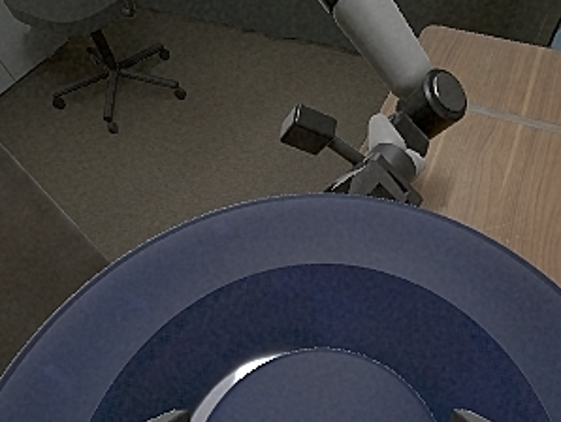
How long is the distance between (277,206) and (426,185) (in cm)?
50.1

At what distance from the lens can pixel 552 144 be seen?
1.954 ft

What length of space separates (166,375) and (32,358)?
0.033 m

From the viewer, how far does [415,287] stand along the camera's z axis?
9.4 centimetres

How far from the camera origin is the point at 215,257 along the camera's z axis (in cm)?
10.6

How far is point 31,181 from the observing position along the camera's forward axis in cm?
36.8

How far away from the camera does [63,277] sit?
16.18 inches

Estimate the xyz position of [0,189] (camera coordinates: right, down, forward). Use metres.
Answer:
(-0.205, -0.009, 0.342)

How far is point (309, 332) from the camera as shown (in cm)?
9.3

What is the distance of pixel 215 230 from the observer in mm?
115

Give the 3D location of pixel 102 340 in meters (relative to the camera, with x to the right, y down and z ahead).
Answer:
(-0.039, 0.031, 0.095)

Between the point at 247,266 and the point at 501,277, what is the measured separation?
6.5cm

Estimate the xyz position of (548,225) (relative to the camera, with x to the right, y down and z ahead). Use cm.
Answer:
(36.5, 2.3, 50.4)

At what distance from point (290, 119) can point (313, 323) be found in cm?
31.2

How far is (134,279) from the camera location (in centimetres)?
10.6

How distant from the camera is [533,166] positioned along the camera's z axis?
1.875ft
